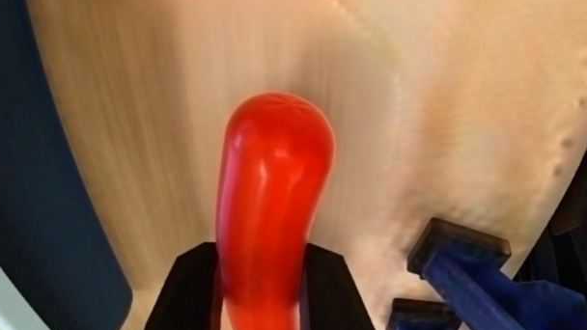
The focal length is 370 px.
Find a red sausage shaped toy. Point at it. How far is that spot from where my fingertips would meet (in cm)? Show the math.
Where the fingertips would meet: pixel (261, 263), depth ≈ 12.0 cm
Red sausage shaped toy: pixel (282, 130), depth ≈ 7.6 cm
Forward = object depth - fingertip depth = 7.6 - 12.0 = -4.4 cm
Right of the fingertips ≈ 0.4 cm
Down from the fingertips ≈ -3.7 cm
Straight-line distance = √(forward² + right² + down²) = √((-4.4)² + 0.4² + (-3.7)²) = 5.8 cm
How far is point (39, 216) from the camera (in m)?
0.13
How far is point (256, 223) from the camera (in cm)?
8.8
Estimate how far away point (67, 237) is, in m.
0.15
